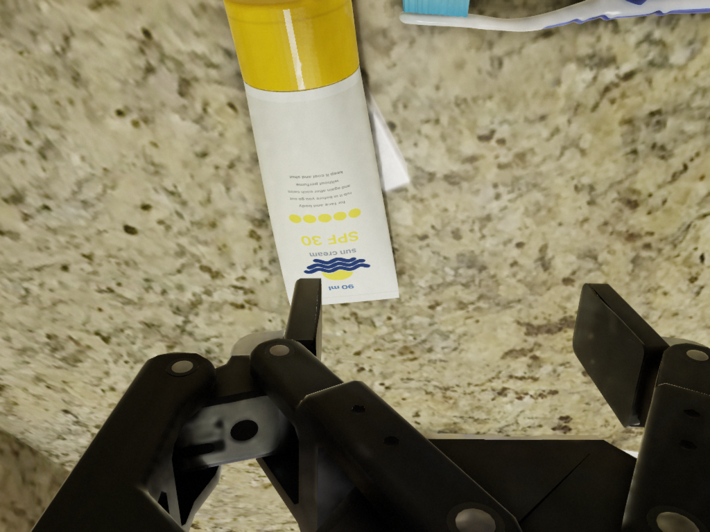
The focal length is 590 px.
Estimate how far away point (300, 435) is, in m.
0.101
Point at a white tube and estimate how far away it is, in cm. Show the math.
Position in the image: (289, 122)
Endpoints: (258, 157), (372, 138)
Size in the image = sqrt((372 - 258)^2 + (157 - 138)^2) = 116 px
Physical size: about 4.6 cm
Depth = focal length * physical size / size in the image = 590 * 4.6 / 116 = 23.4 cm
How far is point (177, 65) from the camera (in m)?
0.230
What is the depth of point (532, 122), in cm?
24.4
